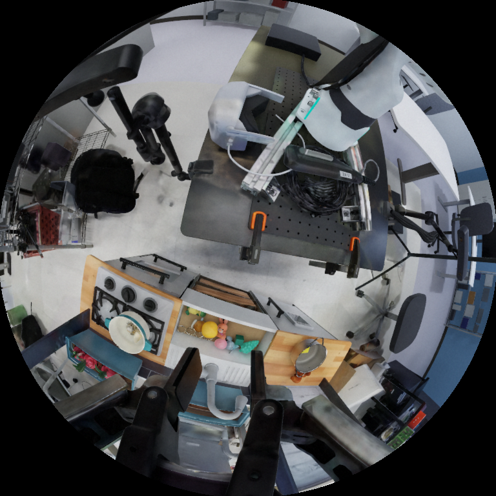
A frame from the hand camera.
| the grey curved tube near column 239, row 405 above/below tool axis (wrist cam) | 39.6 cm down |
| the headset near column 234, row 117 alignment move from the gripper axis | 1.2 cm left / 30.4 cm up |
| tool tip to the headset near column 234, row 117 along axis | 21.0 cm |
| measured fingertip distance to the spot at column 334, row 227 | 39.2 cm |
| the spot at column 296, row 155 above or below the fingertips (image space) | above |
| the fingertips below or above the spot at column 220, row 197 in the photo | below |
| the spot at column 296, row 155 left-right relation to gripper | right |
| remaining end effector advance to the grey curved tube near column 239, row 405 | 21.0 cm |
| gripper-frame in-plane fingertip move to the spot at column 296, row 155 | 10.7 cm right / 22.4 cm up |
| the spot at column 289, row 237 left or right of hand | right |
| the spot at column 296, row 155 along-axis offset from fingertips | 22.4 cm |
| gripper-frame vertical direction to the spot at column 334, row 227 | up |
